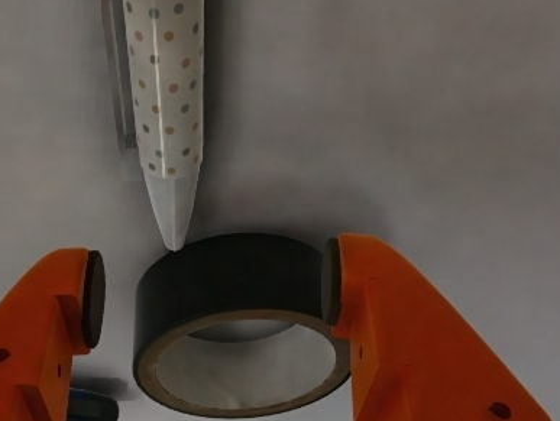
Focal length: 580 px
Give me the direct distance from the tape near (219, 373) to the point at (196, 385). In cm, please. Approximately 0.7 cm.
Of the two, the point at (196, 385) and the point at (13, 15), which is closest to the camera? The point at (13, 15).
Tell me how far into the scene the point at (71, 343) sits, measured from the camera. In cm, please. Approximately 6.2 cm.
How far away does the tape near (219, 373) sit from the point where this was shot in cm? Approximately 14.2 cm.
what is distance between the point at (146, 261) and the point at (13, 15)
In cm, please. Approximately 6.0 cm.
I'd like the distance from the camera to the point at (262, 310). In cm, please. Approximately 10.8 cm.
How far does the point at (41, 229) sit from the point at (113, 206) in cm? Approximately 1.6 cm.
